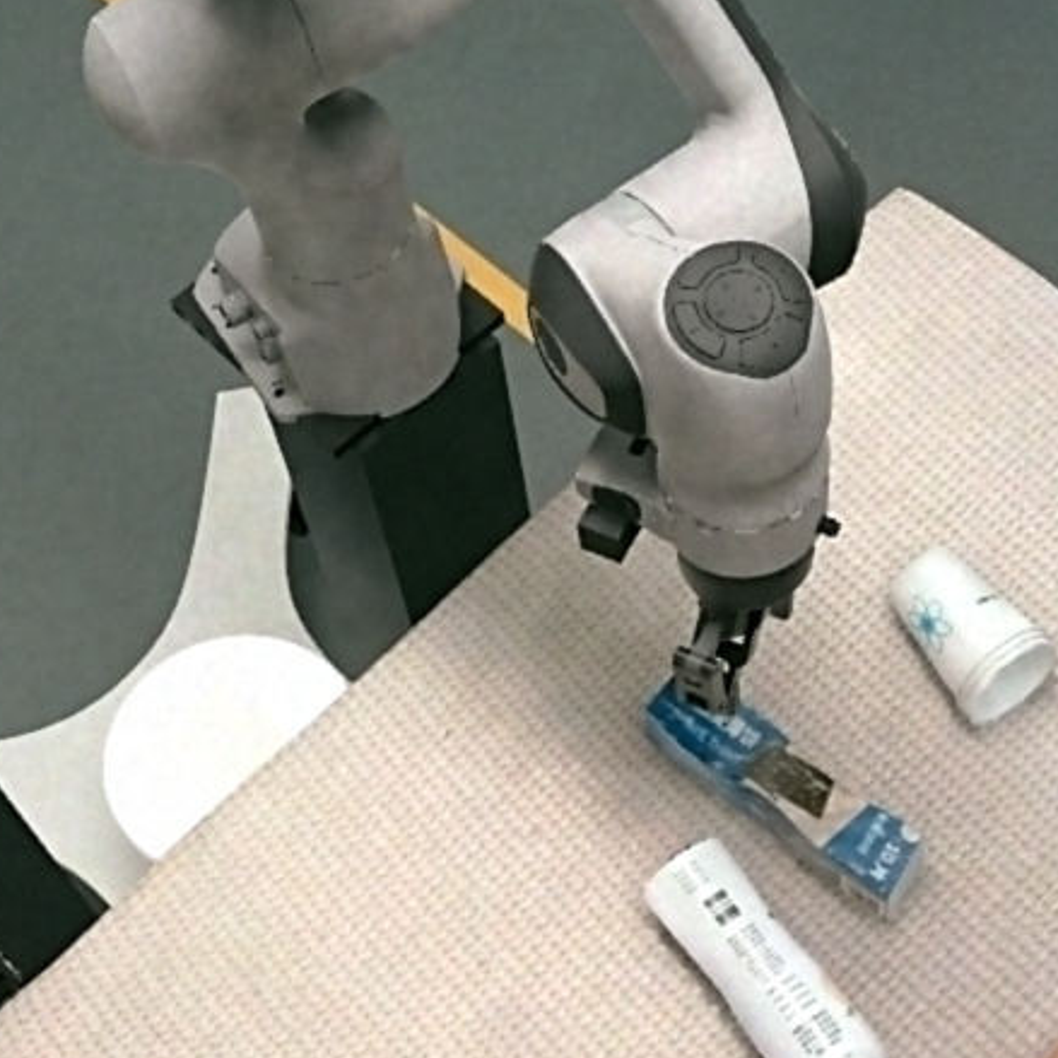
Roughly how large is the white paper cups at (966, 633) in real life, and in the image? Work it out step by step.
Real size ≈ 11.6 cm
Edge pixels: (903, 571), (1029, 696)
Size in pixels = √((1029 − 903)² + (696 − 571)²) = 177 px
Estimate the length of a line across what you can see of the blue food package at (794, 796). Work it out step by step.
Real size ≈ 20.6 cm
Edge pixels: (657, 693), (912, 884)
Size in pixels = √((912 − 657)² + (884 − 693)²) = 319 px
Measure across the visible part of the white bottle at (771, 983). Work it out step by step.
Real size ≈ 5.7 cm
Edge pixels: (735, 1012), (808, 954)
Size in pixels = √((808 − 735)² + (1012 − 954)²) = 93 px
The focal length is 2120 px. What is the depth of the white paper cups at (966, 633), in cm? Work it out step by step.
Depth = focal length × real size / size in pixels = 2120 × 11.6 / 177 = 138.9 cm
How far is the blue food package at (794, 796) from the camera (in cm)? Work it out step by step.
Depth = focal length × real size / size in pixels = 2120 × 20.6 / 319 = 136.9 cm
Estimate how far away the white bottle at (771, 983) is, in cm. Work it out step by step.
Depth = focal length × real size / size in pixels = 2120 × 5.7 / 93 = 129.9 cm
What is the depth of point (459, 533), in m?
1.758
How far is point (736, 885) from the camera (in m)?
1.331
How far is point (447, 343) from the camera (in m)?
1.575
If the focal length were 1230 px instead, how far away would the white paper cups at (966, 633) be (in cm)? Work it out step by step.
Depth = focal length × real size / size in pixels = 1230 × 11.6 / 177 = 80.6 cm
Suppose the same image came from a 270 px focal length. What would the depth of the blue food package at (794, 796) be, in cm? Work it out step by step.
Depth = focal length × real size / size in pixels = 270 × 20.6 / 319 = 17.4 cm
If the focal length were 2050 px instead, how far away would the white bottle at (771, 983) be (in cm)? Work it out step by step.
Depth = focal length × real size / size in pixels = 2050 × 5.7 / 93 = 125.6 cm
